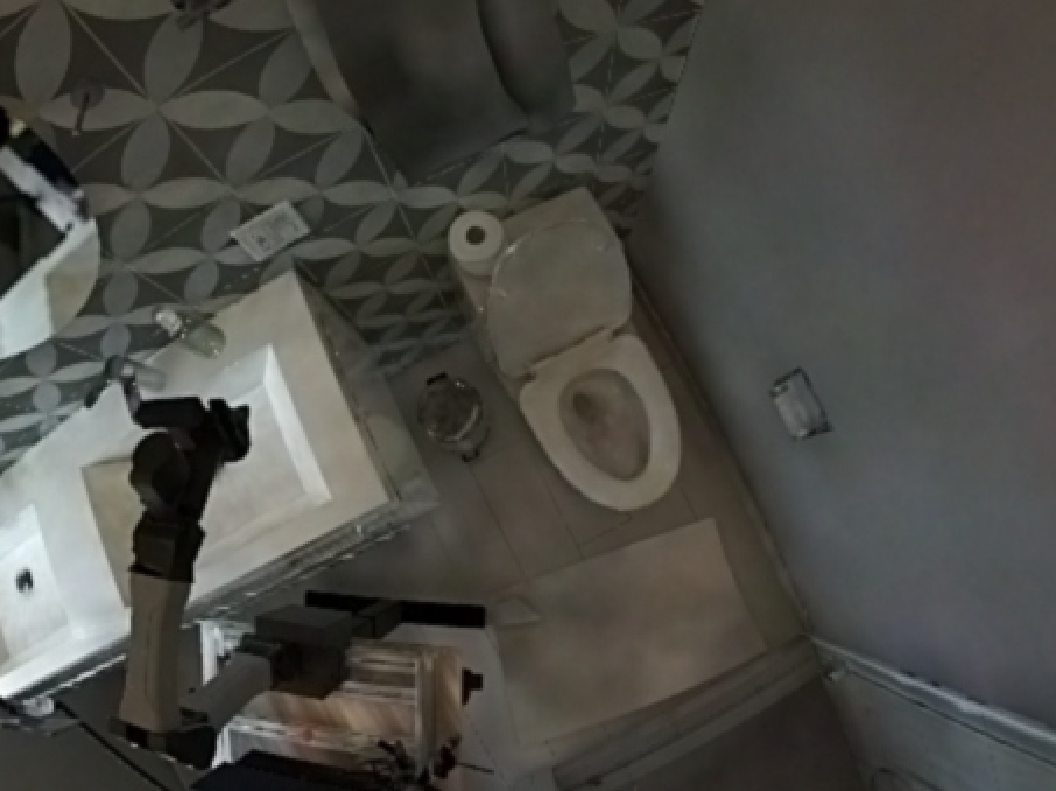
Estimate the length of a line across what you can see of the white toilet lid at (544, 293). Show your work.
Real size ~ 35.5 cm
Edges: (485, 323), (624, 255)
Size in the image = sqrt((624 - 485)**2 + (323 - 255)**2) = 155 px
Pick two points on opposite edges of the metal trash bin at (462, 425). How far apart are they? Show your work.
Real size ~ 18.2 cm
Edges: (438, 441), (474, 387)
Size in the image = sqrt((474 - 438)**2 + (441 - 387)**2) = 65 px
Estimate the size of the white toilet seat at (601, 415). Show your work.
Real size ~ 45.5 cm
Edges: (567, 345), (647, 506)
Size in the image = sqrt((647 - 567)**2 + (506 - 345)**2) = 180 px
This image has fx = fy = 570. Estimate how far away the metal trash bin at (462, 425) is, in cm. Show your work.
Distance = focal length * real size / size in the image = 570 * 18.2 / 65 = 159.6 cm
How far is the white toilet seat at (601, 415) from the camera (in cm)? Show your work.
Distance = focal length * real size / size in the image = 570 * 45.5 / 180 = 144.1 cm
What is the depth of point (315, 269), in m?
1.060
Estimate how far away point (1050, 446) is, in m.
0.542
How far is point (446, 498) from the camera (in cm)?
182.7
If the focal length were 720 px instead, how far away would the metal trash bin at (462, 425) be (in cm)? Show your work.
Distance = focal length * real size / size in the image = 720 * 18.2 / 65 = 201.6 cm
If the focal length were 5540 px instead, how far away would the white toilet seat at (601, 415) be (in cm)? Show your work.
Distance = focal length * real size / size in the image = 5540 * 45.5 / 180 = 1400.4 cm
